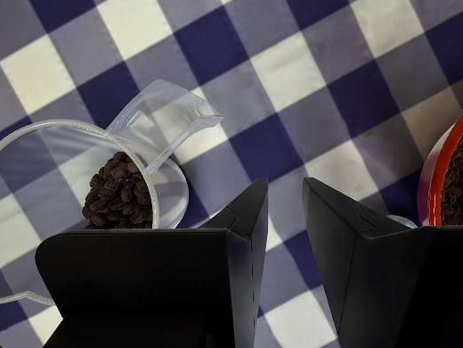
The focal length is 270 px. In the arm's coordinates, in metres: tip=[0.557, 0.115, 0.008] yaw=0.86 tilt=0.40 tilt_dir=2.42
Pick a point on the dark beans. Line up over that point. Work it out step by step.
Dark beans: at (132, 194)
Spot straight below the gripper: (274, 178)
Gap right in the picture ~ -0.095 m
Gap up in the picture ~ -0.008 m
Picture right, in the arm's axes = (cos(yaw), sin(yaw)) = (cos(0.86), sin(0.86)) = (0.652, 0.758)
Picture up, in the arm's axes = (-sin(yaw), cos(yaw)) = (-0.758, 0.652)
Move = gap right * picture right + gap up * picture up = -0.095 * (0.652, 0.758) + (-0.008) * (-0.758, 0.652) = (-0.056, -0.077) m
Target = tip + move = (0.557, 0.115) + (-0.056, -0.077) = (0.501, 0.038) m
Distance to move = sqrt((-0.056)**2 + (-0.077)**2) = 0.095 m
Lined up before the move (within 0.02 m)? 0.095 >= 0.02, so no
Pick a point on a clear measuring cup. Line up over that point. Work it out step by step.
Clear measuring cup: at (58, 161)
Spot straight below the gripper: (274, 178)
Gap right in the picture ~ -0.124 m
Gap up in the picture ~ 0.015 m
Picture right, in the arm's axes = (cos(yaw), sin(yaw)) = (cos(0.86), sin(0.86)) = (0.652, 0.758)
Picture up, in the arm's axes = (-sin(yaw), cos(yaw)) = (-0.758, 0.652)
Move = gap right * picture right + gap up * picture up = -0.124 * (0.652, 0.758) + 0.015 * (-0.758, 0.652) = (-0.092, -0.084) m
Target = tip + move = (0.557, 0.115) + (-0.092, -0.084) = (0.465, 0.031) m
Distance to move = sqrt((-0.092)**2 + (-0.084)**2) = 0.125 m
Lined up before the move (within 0.02 m)? 0.125 >= 0.02, so no
